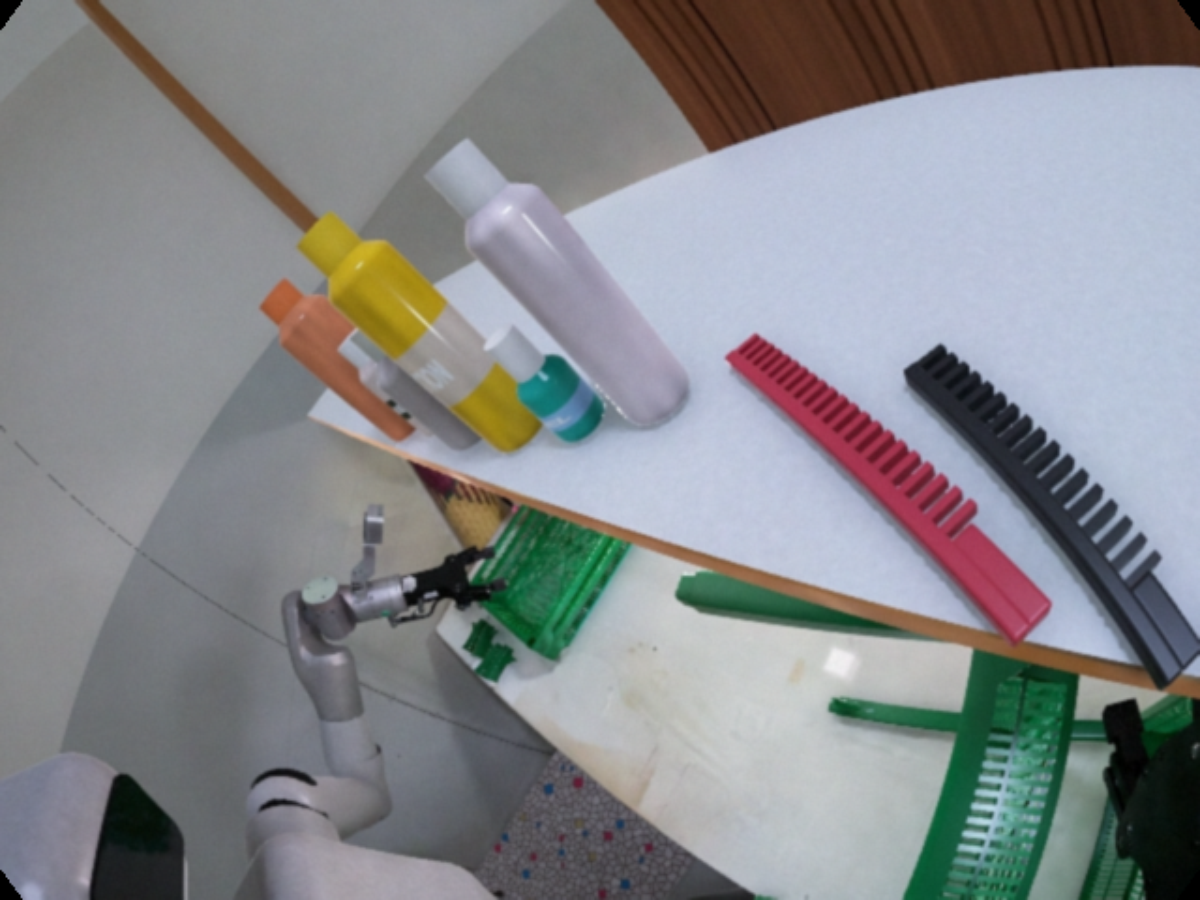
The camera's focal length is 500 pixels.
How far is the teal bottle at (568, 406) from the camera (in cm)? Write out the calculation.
Actual size ~ 3.3 cm
Edge pixels: (536, 374), (593, 431)
Size in the image = sqrt((593 - 536)**2 + (431 - 374)**2) = 81 px
Distance from the camera = focal length * actual size / size in the image = 500 * 3.3 / 81 = 20.4 cm
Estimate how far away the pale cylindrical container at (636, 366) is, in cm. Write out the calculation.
Actual size ~ 2.8 cm
Edge pixels: (549, 334), (614, 278)
Size in the image = sqrt((614 - 549)**2 + (334 - 278)**2) = 86 px
Distance from the camera = focal length * actual size / size in the image = 500 * 2.8 / 86 = 16.3 cm
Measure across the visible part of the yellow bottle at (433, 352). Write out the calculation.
Actual size ~ 3.4 cm
Edge pixels: (410, 376), (466, 320)
Size in the image = sqrt((466 - 410)**2 + (376 - 320)**2) = 79 px
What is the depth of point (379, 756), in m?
0.614
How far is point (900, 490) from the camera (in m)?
0.101
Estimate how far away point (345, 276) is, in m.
0.173
